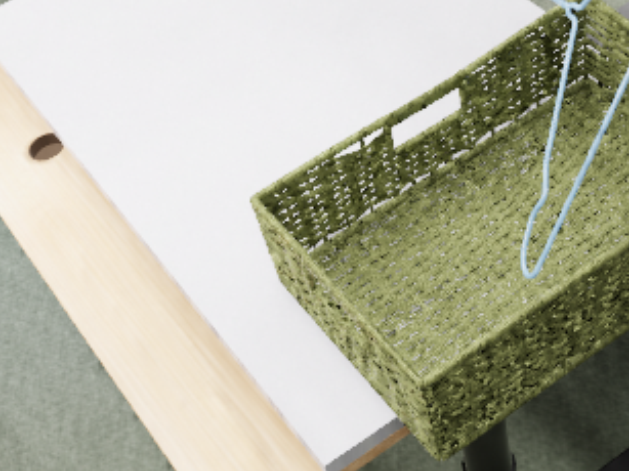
Depth of the spot at (19, 437) minus depth of the spot at (46, 64)? Approximately 0.44 m.
What distance is the green woven basket at pixel (502, 347) from the camera at? Approximately 0.95 m.
How far into the scene is the spot at (316, 357), counting from the camera? Approximately 1.10 m.
Tell me how far into the scene the spot at (17, 25) sits, measured from the camera. Approximately 1.49 m.
depth check: the spot at (95, 259) vs the spot at (564, 416), which is farther The spot at (564, 416).
How far is the green woven basket at pixel (502, 347) located from the spot at (564, 416)? Approximately 0.81 m.
